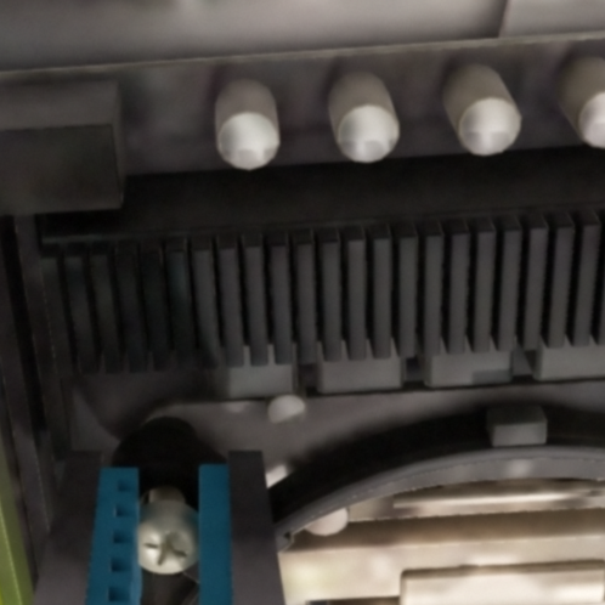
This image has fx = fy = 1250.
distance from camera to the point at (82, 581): 112 millimeters.
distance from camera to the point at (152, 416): 145 millimeters.
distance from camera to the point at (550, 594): 152 millimeters.
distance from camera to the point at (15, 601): 152 millimeters.
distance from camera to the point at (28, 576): 157 millimeters.
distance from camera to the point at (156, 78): 128 millimeters.
